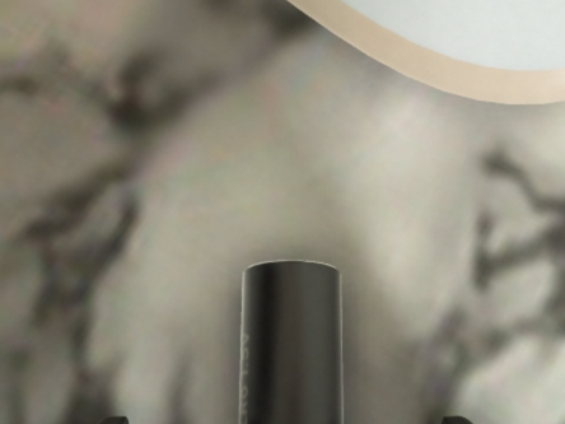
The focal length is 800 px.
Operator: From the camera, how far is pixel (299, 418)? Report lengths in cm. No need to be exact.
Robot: 10 cm.
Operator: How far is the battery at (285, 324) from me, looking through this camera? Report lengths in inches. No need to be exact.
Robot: 4 in.
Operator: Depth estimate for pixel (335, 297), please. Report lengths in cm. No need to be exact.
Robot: 11 cm.
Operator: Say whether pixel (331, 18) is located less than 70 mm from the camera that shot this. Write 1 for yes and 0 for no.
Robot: 0
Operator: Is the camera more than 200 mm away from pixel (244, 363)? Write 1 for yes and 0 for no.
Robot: 0
